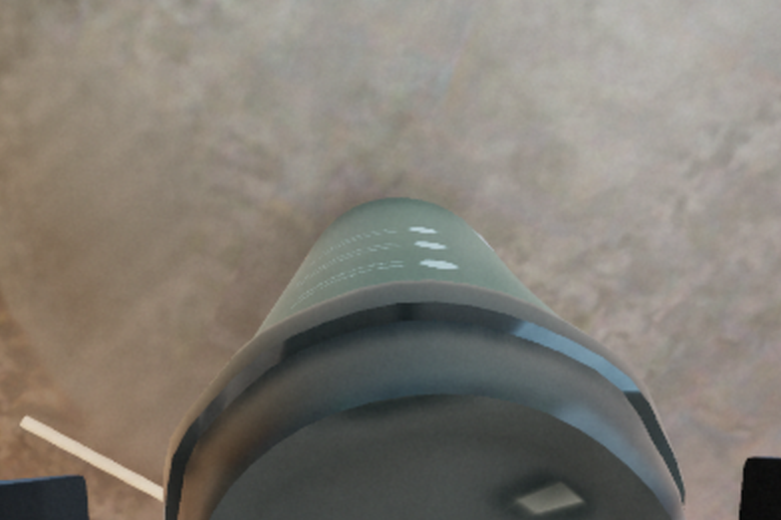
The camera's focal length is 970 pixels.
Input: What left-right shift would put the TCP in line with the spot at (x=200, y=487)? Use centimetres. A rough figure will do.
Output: From here, 3 cm left.
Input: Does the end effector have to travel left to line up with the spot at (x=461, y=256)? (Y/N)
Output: N.
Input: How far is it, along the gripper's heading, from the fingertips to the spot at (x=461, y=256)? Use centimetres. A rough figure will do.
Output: Approx. 7 cm.
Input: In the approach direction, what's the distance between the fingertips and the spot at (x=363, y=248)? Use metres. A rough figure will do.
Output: 0.07 m along the approach axis.
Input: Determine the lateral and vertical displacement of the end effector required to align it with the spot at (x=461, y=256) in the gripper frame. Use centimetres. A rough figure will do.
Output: Shift 1 cm right and 2 cm up.
